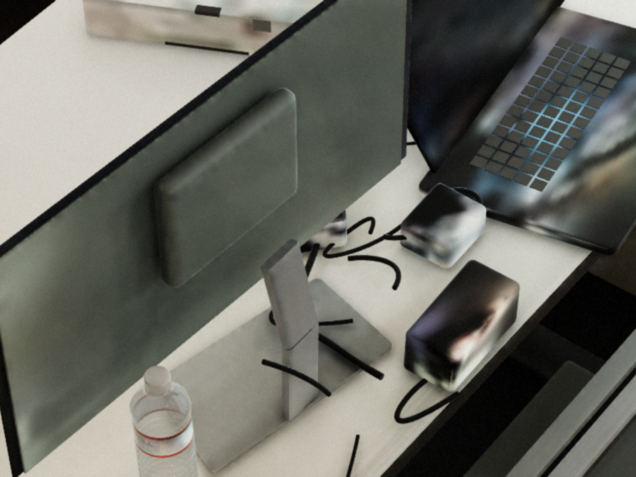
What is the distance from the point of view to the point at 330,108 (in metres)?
2.331

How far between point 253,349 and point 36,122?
44.6 centimetres

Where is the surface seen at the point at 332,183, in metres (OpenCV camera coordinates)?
(0.015, -0.058, 2.422)

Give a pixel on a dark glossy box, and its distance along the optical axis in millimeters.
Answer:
[450, 337], 2413 millimeters

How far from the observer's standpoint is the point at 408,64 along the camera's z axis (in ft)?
7.930

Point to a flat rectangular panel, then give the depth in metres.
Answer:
[108, 270], 2.172 metres

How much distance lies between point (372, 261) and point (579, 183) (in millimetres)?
258

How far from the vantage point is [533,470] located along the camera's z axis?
2545 mm

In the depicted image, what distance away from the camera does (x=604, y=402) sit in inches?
103.22

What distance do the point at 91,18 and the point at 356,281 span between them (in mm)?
517

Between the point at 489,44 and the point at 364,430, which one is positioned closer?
the point at 364,430

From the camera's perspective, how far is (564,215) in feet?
8.513

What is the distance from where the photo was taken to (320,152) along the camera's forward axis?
2.367 meters

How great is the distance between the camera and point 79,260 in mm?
2123

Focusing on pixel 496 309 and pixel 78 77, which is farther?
pixel 78 77

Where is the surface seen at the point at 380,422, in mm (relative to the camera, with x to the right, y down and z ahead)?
(65, 193, 2421)

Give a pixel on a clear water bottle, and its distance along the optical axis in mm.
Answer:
(161, 422), 2231 mm

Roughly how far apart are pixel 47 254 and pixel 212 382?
0.421 m

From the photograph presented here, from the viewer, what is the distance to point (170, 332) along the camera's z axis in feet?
7.633

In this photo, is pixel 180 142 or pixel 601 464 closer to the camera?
pixel 180 142
